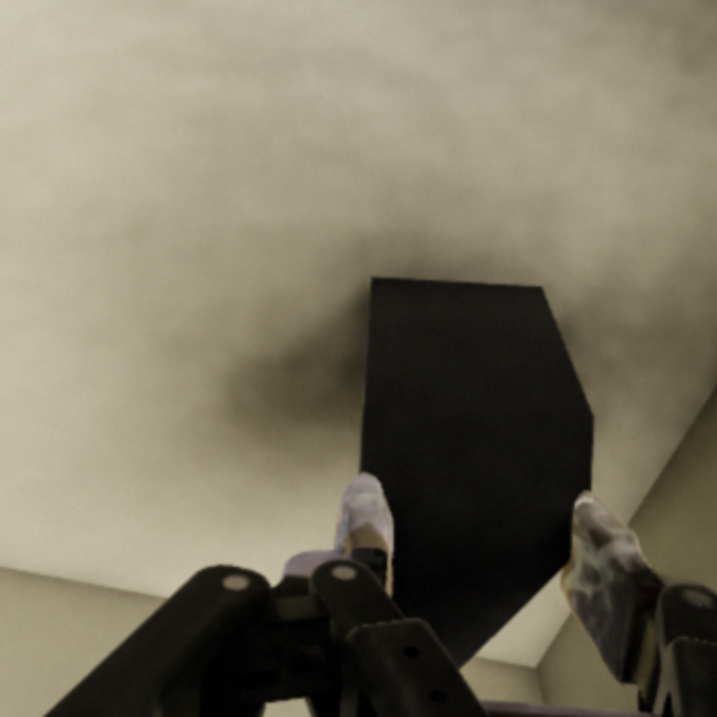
Prompt: Is the black angular block at pixel (441, 423) nearer the camera than the spot at pixel (699, 62), or is it the reverse?
Response: The black angular block at pixel (441, 423)

Prompt: At what distance from the camera does the spot at pixel (639, 27) appear? Report lengths in inches.
Response: 8.0 inches

Prompt: Between the spot at pixel (93, 542) and the spot at pixel (685, 394), which is at greater depth?
Response: The spot at pixel (93, 542)

Prompt: I need to know which is nearer the camera, the spot at pixel (303, 145) or the spot at pixel (456, 658).
Response: The spot at pixel (456, 658)

Prompt: Compute the depth of the spot at pixel (112, 7) in camera coordinates. Report lengths in inches.
Response: 8.0 inches

Prompt: Please estimate how far the spot at pixel (93, 542) lies from the black angular block at pixel (441, 423). Report lengths in inches.
Response: 7.8 inches

